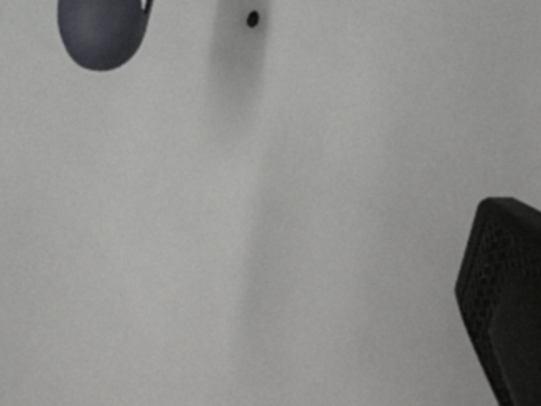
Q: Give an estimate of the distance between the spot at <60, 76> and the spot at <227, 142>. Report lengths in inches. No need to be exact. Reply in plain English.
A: Going straight from the spot at <60, 76> to the spot at <227, 142> covers 4 inches.
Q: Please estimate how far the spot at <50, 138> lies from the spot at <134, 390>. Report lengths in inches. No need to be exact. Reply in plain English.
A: Measured in 3D, the distance from the spot at <50, 138> to the spot at <134, 390> is 6 inches.
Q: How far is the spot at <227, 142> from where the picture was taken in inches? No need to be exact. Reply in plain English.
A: The z-distance from the camera to the spot at <227, 142> is 13 inches.
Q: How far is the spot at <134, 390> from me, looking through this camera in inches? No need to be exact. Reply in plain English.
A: The distance between the lens and the spot at <134, 390> is 12 inches.
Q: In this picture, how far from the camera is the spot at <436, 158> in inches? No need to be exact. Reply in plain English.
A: The picture puts the spot at <436, 158> at a depth of 13 inches.
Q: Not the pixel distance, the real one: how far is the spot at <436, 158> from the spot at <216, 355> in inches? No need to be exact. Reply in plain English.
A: Between the spot at <436, 158> and the spot at <216, 355>, the distance is 7 inches.
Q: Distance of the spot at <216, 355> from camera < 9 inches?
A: no
